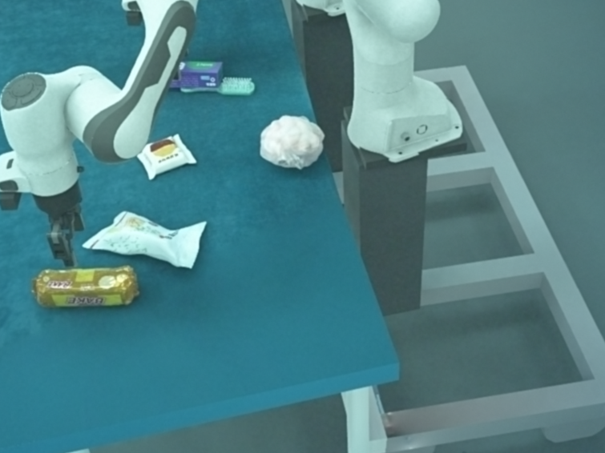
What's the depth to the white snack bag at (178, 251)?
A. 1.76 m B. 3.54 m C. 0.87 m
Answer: A
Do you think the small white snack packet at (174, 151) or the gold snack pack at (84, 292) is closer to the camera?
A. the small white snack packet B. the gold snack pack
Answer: B
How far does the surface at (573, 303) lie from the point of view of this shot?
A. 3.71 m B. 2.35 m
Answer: B
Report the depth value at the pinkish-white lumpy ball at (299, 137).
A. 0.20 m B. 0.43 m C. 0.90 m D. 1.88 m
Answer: D
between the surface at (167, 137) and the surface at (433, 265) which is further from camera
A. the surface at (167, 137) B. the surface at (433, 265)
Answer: B
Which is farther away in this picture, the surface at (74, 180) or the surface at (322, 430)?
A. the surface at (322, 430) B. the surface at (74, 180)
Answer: A
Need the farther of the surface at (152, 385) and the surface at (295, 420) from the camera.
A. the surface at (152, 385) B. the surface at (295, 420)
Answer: B
